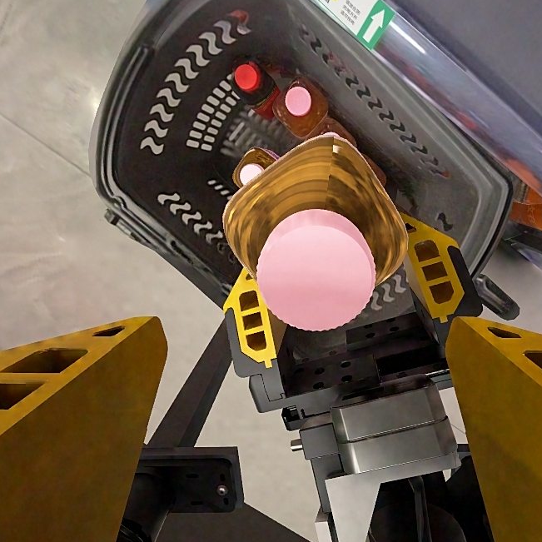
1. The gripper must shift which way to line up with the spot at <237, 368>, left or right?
left
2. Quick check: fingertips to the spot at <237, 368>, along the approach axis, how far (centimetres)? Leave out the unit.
6.1
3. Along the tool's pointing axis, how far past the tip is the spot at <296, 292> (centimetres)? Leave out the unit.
2.0
